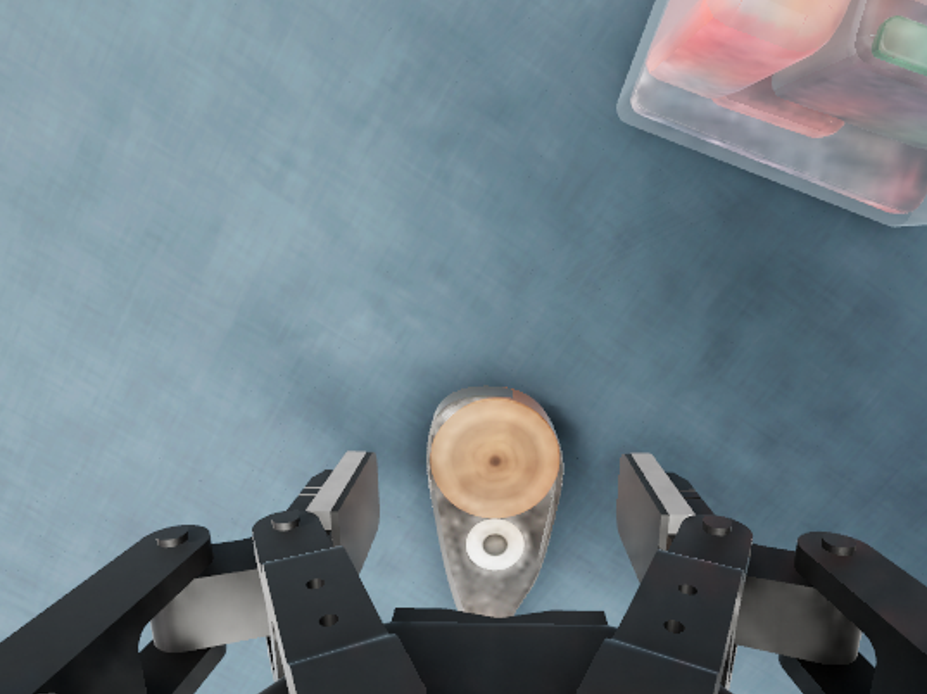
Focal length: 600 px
1. In which direction and by how much should the end effector translate sideways to align with the surface at (163, 418)? Measure in inches.
3.9 to the left
2. Which way, and how far, should the hand shift sideways to be centered on the surface at (182, 299)? Measure in inches.
3.4 to the left
3. Sideways, where's the surface at (83, 384) compared to the fingertips? Measure in inches.
4.7 to the left
4. tcp to the surface at (83, 384) along the approach axis, how far
Measure in inches. Number only.
0.9
5. Tell me whether the jaws would still fall short of the surface at (182, 299) once pushed 0.4 in along their axis.
yes
